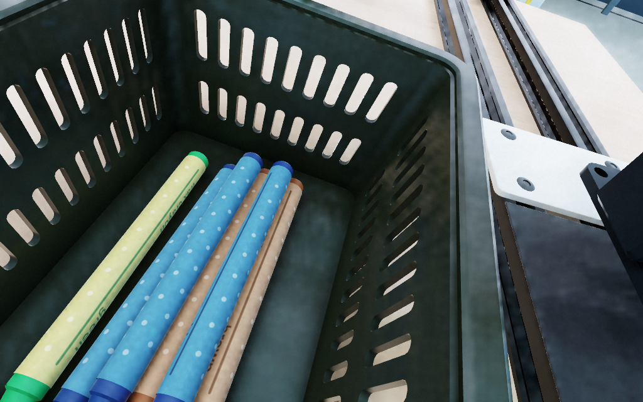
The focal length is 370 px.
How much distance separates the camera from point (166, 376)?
0.267 feet

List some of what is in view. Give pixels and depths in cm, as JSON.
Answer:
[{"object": "yellow-green crayon", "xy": [63, 338], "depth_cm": 8.4}, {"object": "blue crayon", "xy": [245, 173], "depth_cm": 12.3}]

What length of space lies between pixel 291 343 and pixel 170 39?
10.7 cm

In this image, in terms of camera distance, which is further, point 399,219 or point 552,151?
point 552,151

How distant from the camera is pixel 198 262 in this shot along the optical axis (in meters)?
0.100

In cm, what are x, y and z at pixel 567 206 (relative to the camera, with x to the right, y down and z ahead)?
(9.9, 0.2, 15.1)

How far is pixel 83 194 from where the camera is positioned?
0.349 ft

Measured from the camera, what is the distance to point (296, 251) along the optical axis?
12.5cm

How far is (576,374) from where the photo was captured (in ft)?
0.343

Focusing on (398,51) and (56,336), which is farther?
(398,51)

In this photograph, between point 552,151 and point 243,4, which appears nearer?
point 243,4

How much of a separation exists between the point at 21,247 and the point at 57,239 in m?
0.010

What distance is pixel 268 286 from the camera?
11.4 centimetres

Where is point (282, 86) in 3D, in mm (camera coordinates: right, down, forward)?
(-14, -40, 132)

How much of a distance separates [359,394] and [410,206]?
0.044m

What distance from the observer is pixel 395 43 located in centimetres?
11.8

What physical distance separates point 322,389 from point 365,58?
9.7 centimetres

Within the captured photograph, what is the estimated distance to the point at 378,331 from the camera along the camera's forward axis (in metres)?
0.078
